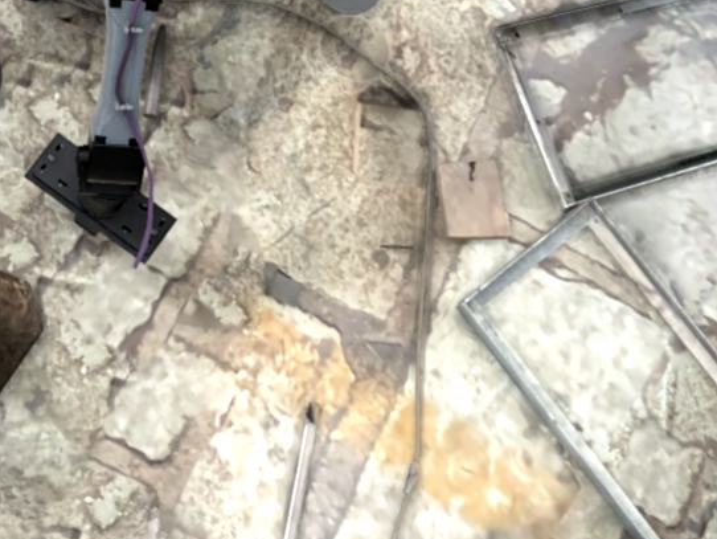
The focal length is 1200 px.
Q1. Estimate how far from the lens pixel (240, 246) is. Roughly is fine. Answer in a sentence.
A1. The distance from the camera to pixel (240, 246) comes out to 1.9 meters.

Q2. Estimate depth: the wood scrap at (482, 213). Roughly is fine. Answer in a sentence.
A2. The scene depth at the wood scrap at (482, 213) is 2.0 meters.

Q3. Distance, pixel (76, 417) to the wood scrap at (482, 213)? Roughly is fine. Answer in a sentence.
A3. The actual distance between pixel (76, 417) and the wood scrap at (482, 213) is close to 0.7 meters.

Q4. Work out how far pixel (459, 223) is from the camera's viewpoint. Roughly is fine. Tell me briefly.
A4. Pixel (459, 223) has a depth from the camera of 2.0 meters.

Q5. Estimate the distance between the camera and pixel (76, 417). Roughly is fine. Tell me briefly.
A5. Pixel (76, 417) lies at roughly 1.7 meters from the camera.

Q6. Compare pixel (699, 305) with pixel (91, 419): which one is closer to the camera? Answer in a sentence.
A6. Looking at pixel (699, 305) and pixel (91, 419), the camera sits closer to pixel (91, 419).

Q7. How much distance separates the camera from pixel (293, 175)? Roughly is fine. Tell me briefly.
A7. In camera coordinates, pixel (293, 175) has a depth of 1.9 meters.

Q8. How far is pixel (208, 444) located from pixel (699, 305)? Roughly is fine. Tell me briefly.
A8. From pixel (208, 444) to pixel (699, 305) it is 0.9 meters.

